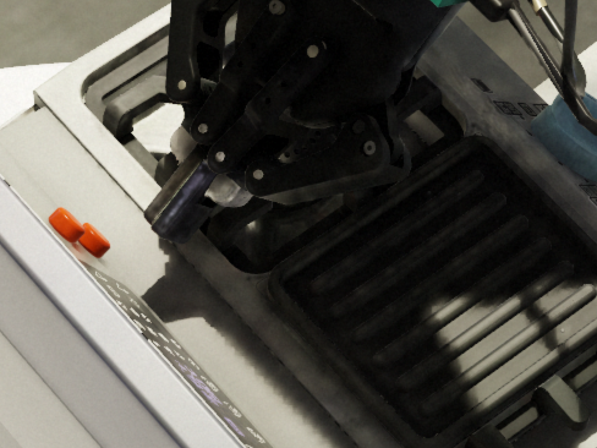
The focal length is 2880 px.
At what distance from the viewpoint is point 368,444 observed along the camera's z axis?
113.7cm

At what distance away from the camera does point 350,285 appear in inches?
46.15

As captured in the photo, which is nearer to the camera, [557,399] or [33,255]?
[33,255]

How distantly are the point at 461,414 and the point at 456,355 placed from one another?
0.085 feet

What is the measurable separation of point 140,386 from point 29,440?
0.531 ft

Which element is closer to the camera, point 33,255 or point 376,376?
point 33,255

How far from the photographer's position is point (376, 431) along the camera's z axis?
1141mm

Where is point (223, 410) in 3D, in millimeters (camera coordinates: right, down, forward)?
(-29, 71, 1098)

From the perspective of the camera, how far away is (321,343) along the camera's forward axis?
45.39 inches

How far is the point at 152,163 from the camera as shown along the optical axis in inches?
47.59

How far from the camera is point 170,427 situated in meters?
0.970

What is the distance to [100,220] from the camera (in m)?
1.187

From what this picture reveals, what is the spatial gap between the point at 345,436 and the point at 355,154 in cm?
11.9

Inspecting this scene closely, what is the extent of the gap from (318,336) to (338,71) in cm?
11.3

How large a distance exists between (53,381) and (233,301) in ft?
0.444

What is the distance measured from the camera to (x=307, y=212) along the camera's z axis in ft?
4.034

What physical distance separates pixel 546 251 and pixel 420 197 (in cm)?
5.7

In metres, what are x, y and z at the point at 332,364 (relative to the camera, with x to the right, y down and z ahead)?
(0.013, 0.056, 1.152)

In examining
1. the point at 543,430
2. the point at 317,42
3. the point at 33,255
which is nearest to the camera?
the point at 33,255

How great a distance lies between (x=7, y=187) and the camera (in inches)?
40.07

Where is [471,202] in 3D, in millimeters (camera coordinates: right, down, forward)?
(72, -9, 1195)

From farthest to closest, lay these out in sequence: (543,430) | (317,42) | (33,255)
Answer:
(543,430)
(317,42)
(33,255)

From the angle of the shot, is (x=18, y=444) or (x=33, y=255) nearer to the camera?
(x=33, y=255)
